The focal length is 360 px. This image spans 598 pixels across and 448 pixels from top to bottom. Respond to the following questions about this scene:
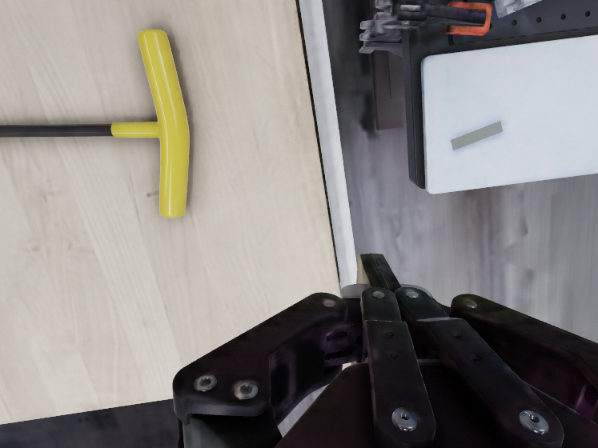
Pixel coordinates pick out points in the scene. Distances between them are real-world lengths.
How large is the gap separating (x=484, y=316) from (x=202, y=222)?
227mm

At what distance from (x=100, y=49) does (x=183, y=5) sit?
0.220 ft

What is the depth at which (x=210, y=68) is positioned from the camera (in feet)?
0.84

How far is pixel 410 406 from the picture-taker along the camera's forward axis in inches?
2.87

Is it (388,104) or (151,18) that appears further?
(388,104)

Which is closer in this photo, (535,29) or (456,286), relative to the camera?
(535,29)

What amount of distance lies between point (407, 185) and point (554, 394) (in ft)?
3.58

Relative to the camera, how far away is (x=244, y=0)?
241mm

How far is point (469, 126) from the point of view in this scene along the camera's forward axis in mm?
381

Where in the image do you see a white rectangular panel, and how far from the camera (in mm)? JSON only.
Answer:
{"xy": [583, 97], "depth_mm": 370}

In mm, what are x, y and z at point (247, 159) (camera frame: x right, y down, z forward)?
(-39, -50, 275)

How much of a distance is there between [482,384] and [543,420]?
0.041ft

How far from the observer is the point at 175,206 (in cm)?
26.8

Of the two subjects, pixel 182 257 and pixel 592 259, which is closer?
pixel 182 257

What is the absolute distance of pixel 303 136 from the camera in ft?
0.88

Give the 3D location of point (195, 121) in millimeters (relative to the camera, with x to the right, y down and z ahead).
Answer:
(-76, -77, 267)

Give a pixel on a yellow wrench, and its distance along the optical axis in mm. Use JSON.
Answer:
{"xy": [174, 159], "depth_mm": 256}

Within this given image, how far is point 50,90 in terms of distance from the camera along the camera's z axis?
262 millimetres

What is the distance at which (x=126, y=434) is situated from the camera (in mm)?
1468
